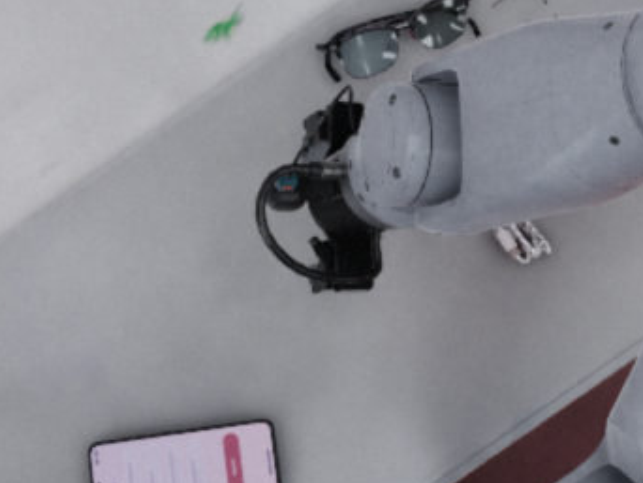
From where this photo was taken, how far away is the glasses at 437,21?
It's roughly 1.130 metres from the lens.
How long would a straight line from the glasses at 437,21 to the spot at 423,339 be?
Best guess: 0.272 metres.
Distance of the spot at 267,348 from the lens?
The depth is 1.106 metres.
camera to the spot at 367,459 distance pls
I'd say 1.080 metres.
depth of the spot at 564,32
The camera is 0.700 metres from the spot at 564,32.
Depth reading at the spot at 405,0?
It's about 1.156 metres away.
